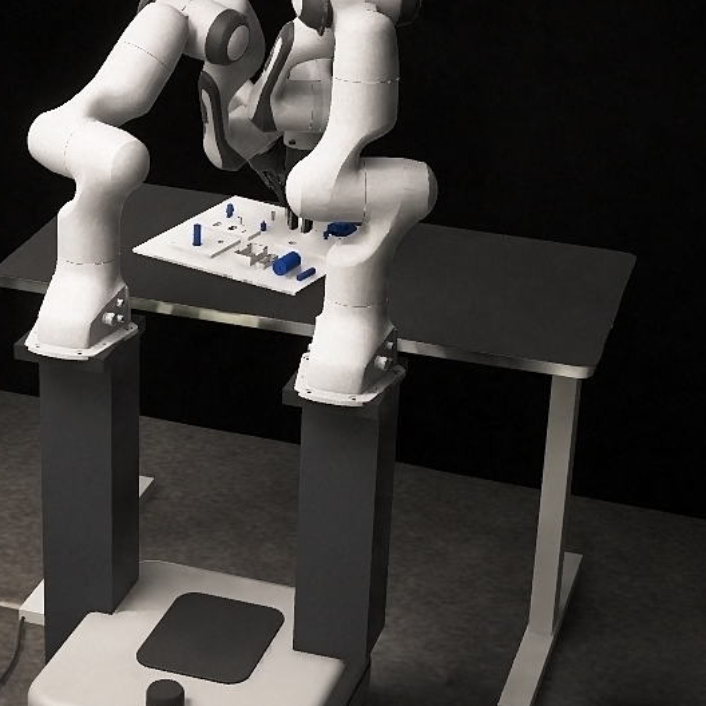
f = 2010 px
### Give me the direct distance from point (112, 58) to point (523, 355). Report lengths in m. Number only.
0.91

### How far does the camera sit from point (51, 252)? Report lengths in m. Number only.
4.02

### What's the camera depth reading for point (165, 58)? Report lengths in m. Number only.
3.52

### Checking: how far is point (523, 355) from my camera right now? Report lengths in m. Number only.
3.68

